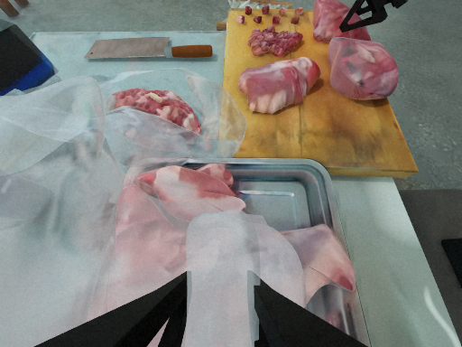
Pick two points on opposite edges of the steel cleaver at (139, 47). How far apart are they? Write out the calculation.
Real size ≈ 30.6 cm
Edge pixels: (90, 48), (211, 47)
Size in pixels = sqrt((211 - 90)^2 + (48 - 47)^2) = 121 px
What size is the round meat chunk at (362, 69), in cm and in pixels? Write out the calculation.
Real size ≈ 11.6 cm
Edge pixels: (358, 99), (366, 40)
Size in pixels = sqrt((366 - 358)^2 + (99 - 40)^2) = 60 px
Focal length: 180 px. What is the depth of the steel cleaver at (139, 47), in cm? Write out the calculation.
Distance from the camera = focal length * real size / size in pixels = 180 * 30.6 / 121 = 45.5 cm
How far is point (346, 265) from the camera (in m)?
0.212
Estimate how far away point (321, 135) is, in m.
0.314
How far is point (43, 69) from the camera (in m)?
0.296
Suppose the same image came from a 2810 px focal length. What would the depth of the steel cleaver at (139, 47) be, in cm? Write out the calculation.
Distance from the camera = focal length * real size / size in pixels = 2810 * 30.6 / 121 = 710.6 cm
